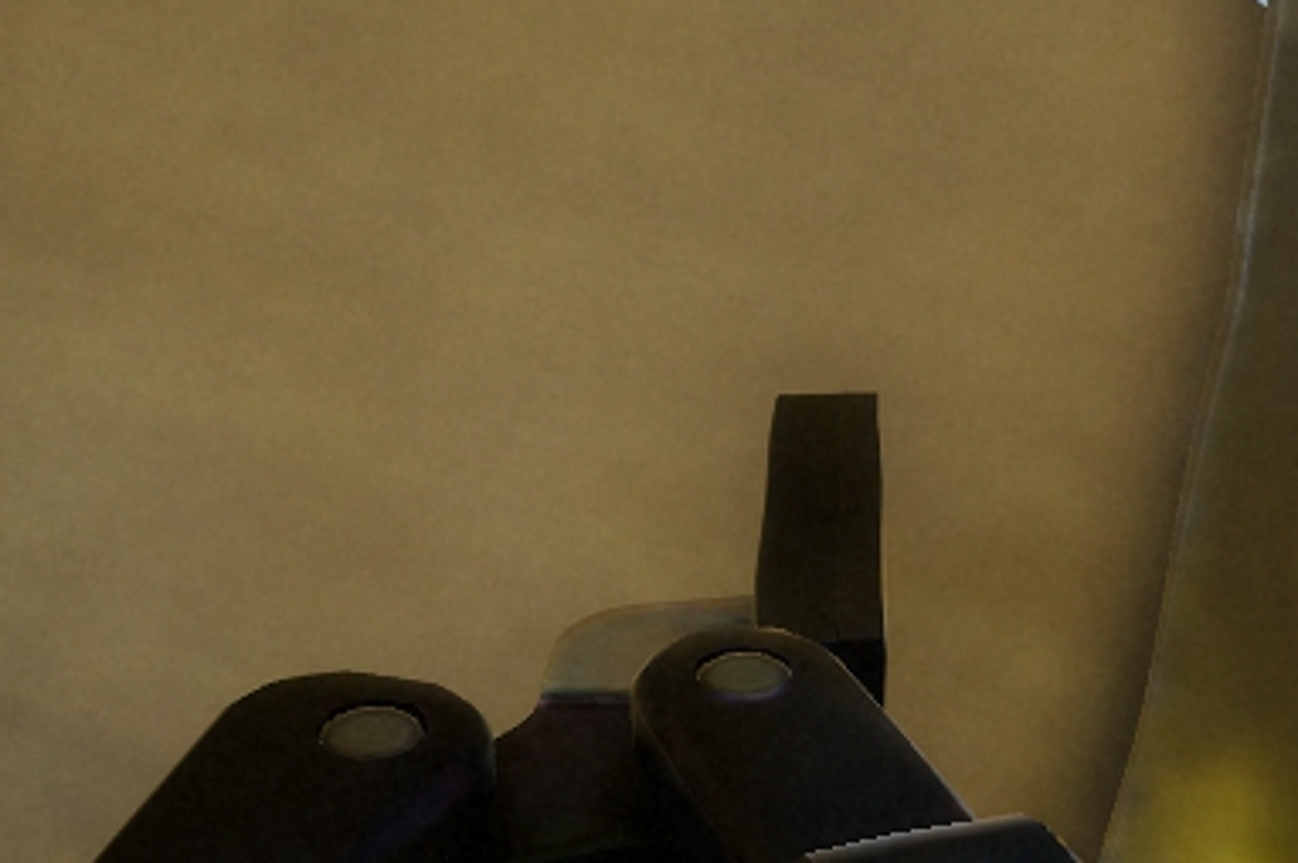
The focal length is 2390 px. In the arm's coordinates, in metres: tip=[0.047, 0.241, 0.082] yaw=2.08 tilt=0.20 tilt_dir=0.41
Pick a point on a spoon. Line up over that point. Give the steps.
Spoon: at (1194, 813)
Going straight down, the gripper lands at: (1220, 347)
Offset right in the image ≈ 0.003 m
Offset up in the image ≈ -0.046 m
Image right, in the arm's axes = (cos(yaw), sin(yaw)) = (cos(2.08), sin(2.08)) = (-0.487, 0.873)
Image up, in the arm's axes = (-sin(yaw), cos(yaw)) = (-0.873, -0.487)
Move = offset right · image right + offset up · image up = 0.003 · (-0.487, 0.873) + (-0.046) · (-0.873, -0.487) = (0.039, 0.025) m
Goal = tip + move = (0.047, 0.241) + (0.039, 0.025) = (0.086, 0.266) m
Distance to move = √(0.039² + 0.025²) = 0.046 m
Lined up to begin with (within 0.02 m)? 0.046 ≥ 0.02, so no
